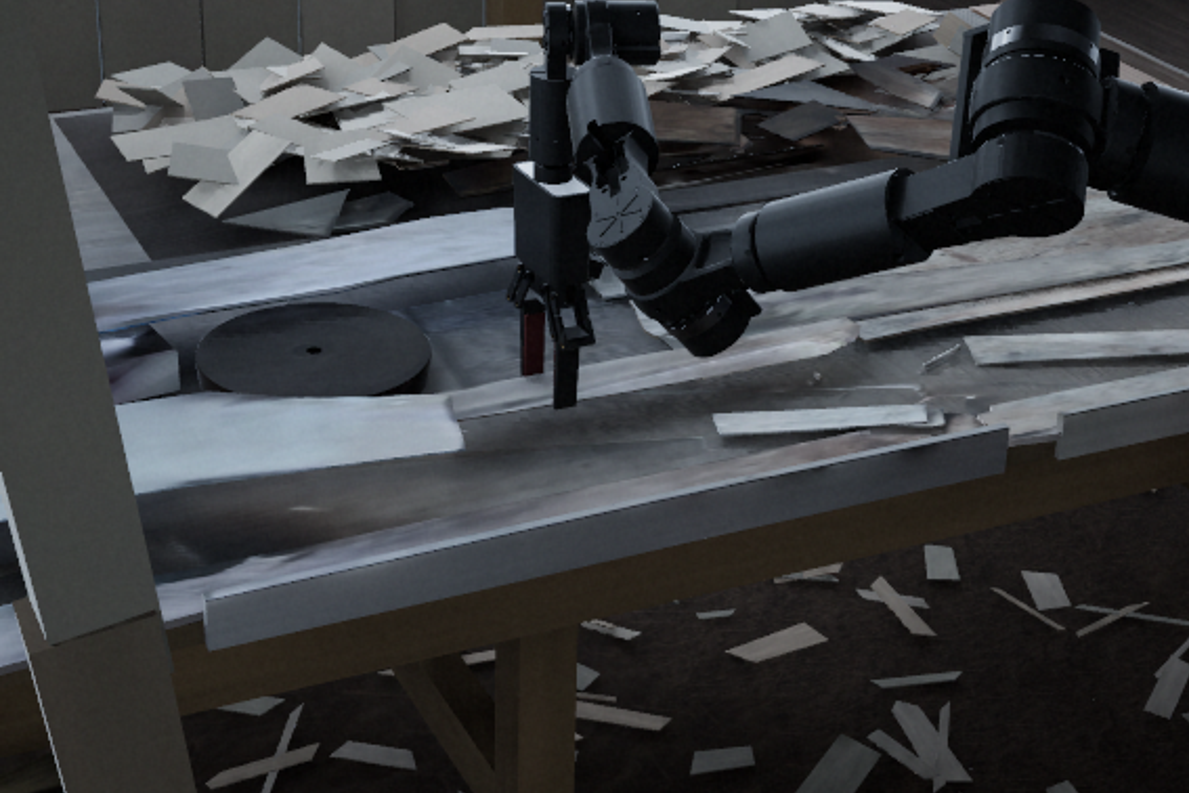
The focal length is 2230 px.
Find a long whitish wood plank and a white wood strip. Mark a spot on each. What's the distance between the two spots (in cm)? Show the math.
Long whitish wood plank: at (489, 229), depth: about 250.8 cm
White wood strip: at (789, 422), depth: about 220.0 cm
Offset across the image: about 38.0 cm
Depth offset = 250.8 - 220.0 = 30.8 cm
Straight-line distance = sqrt(offset across the image^2 + depth offset^2) = sqrt(38.0^2 + 30.8^2) = 48.9 cm
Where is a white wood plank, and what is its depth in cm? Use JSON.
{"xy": [231, 424], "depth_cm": 202.6}
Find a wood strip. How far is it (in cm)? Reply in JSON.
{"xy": [642, 370], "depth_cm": 225.0}
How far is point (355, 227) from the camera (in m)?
2.554
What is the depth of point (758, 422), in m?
2.201
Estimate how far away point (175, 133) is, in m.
2.676
